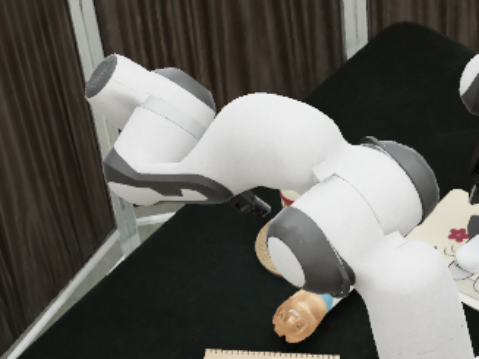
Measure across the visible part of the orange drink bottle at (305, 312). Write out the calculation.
Actual span ≈ 6.3 cm
Edge pixels: (288, 297), (318, 323)
Apparent span = √((318 - 288)² + (323 - 297)²) = 40 px
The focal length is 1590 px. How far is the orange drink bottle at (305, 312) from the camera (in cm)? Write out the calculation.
Depth = focal length · actual span / apparent span = 1590 · 6.3 / 40 = 250.4 cm
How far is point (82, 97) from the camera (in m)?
3.252
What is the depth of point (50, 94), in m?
3.144
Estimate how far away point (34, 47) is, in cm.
304.0
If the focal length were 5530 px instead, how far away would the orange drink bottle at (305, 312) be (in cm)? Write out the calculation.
Depth = focal length · actual span / apparent span = 5530 · 6.3 / 40 = 871.0 cm
